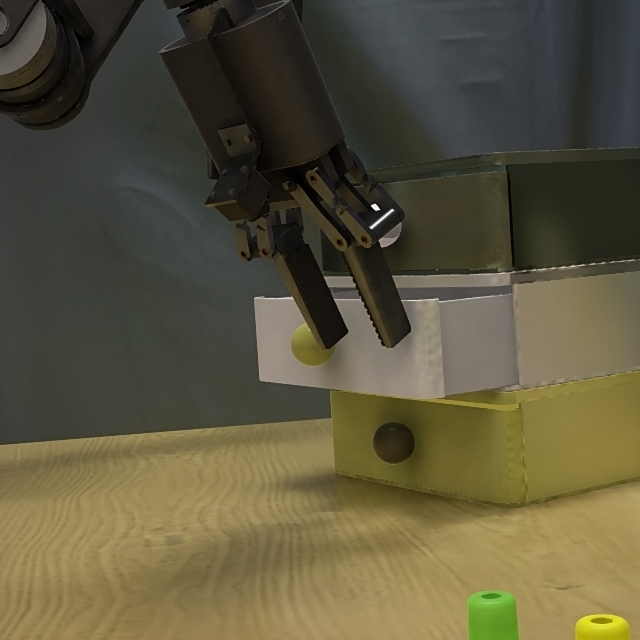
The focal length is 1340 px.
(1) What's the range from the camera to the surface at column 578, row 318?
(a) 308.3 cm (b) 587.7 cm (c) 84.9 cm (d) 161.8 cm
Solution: c
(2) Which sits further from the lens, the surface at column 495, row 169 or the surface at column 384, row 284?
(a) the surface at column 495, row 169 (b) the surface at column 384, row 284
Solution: a
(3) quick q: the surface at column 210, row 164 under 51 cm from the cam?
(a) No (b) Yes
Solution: a
